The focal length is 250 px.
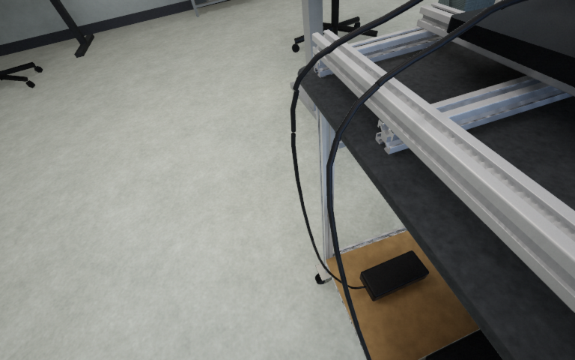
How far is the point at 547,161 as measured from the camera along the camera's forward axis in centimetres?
16.8

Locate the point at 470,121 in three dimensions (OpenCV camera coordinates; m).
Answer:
(0.142, -0.045, 0.194)

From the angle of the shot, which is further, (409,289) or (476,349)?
(409,289)

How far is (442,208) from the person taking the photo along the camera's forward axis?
155 millimetres

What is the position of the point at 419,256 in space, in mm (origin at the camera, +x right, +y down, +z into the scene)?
(324, 188, 615)

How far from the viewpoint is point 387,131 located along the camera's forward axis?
0.188 meters

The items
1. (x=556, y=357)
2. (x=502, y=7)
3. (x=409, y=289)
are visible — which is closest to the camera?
(x=556, y=357)

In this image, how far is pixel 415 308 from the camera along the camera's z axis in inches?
21.37

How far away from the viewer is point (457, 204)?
156mm

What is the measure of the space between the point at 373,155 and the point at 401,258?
0.480 m

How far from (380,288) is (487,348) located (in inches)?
11.93

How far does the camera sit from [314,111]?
4.328 ft

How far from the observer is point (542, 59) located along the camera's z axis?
16.5 centimetres

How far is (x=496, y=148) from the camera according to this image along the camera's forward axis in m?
0.182

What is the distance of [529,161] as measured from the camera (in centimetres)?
17.0

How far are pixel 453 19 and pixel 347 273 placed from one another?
53.7cm

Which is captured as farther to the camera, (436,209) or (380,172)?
(380,172)

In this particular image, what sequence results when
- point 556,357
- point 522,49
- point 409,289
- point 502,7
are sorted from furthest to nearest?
point 409,289, point 522,49, point 502,7, point 556,357

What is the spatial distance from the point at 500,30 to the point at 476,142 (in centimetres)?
12.3

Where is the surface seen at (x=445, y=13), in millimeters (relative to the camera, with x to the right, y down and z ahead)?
(162, -172, 258)

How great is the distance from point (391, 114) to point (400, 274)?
0.490m

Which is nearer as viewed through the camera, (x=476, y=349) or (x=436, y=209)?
(x=436, y=209)

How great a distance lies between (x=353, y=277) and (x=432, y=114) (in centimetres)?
53.0
